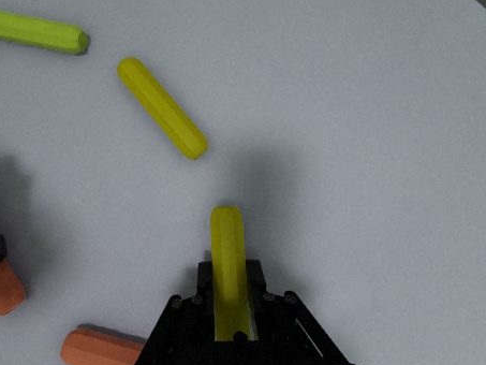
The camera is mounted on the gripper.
The maximum extent of the yellow stick at [157, 108] is roughly 8.3 centimeters.
The yellow stick at [157, 108] is roughly 1.9 centimeters across.
